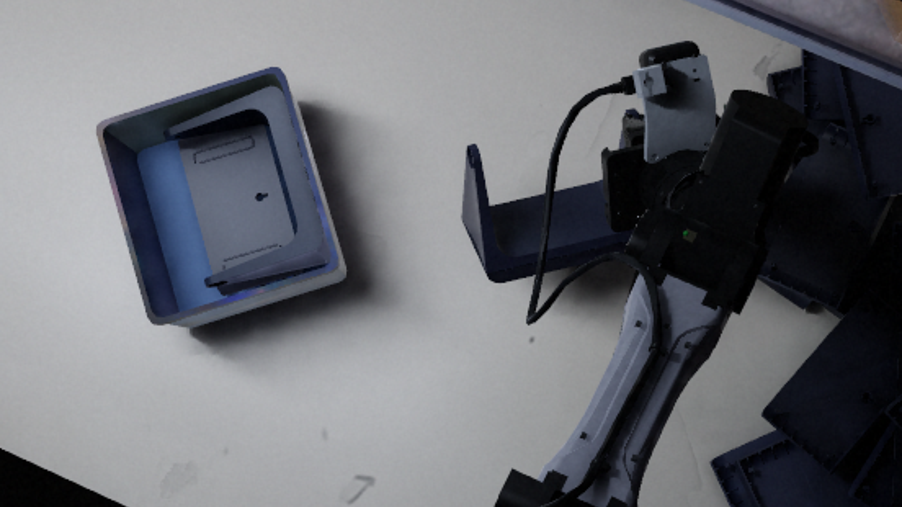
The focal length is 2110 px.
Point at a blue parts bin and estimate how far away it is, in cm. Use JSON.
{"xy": [164, 206], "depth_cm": 175.3}
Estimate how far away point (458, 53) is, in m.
1.756
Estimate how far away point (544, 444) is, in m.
1.708
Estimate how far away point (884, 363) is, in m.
1.664
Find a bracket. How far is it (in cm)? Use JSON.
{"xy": [487, 224], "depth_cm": 160.2}
